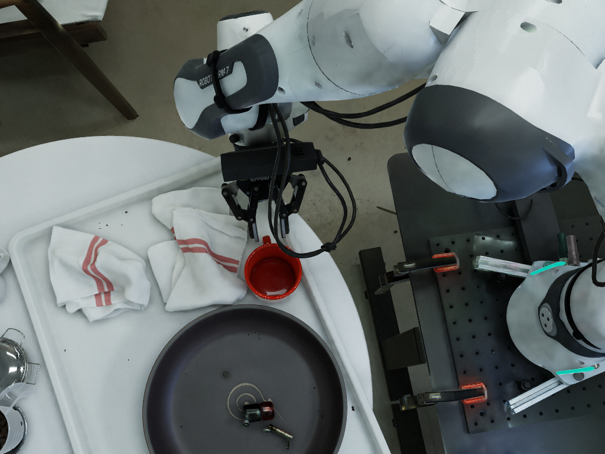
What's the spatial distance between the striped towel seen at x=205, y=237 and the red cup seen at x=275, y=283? About 14.2 centimetres, straight-line.
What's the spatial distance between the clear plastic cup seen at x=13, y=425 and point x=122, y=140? About 50.4 centimetres, straight-line.
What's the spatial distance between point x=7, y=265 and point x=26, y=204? About 11.1 centimetres, straight-line.
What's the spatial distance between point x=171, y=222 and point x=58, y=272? About 19.8 centimetres, straight-line.
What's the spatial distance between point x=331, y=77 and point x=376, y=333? About 124.8 centimetres, straight-line.
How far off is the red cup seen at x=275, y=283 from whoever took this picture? It's roughly 103.2 centimetres from the lens.
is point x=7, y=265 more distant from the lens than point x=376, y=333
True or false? false
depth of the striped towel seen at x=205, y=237 Roughly 101.2 centimetres.
